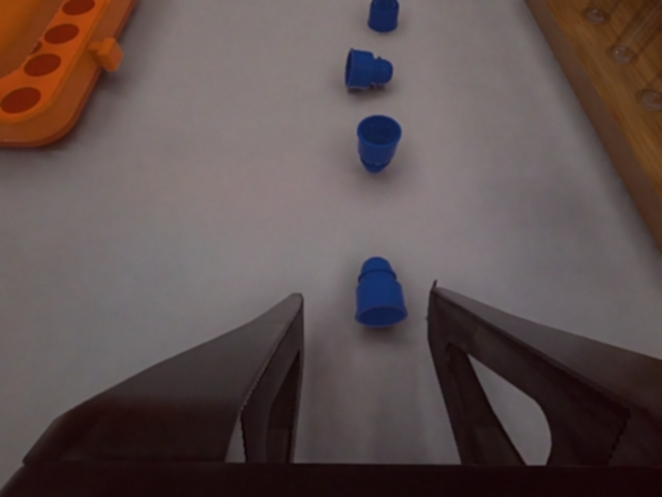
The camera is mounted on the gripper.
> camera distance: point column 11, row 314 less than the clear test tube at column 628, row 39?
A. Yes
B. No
A
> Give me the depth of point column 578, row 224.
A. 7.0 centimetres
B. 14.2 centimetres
B
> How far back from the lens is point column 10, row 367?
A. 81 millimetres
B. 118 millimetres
B
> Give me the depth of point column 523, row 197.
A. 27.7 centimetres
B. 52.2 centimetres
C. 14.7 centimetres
C
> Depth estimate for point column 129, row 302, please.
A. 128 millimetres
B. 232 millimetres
A
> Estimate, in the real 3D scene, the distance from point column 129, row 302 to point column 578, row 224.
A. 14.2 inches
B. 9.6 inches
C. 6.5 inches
C
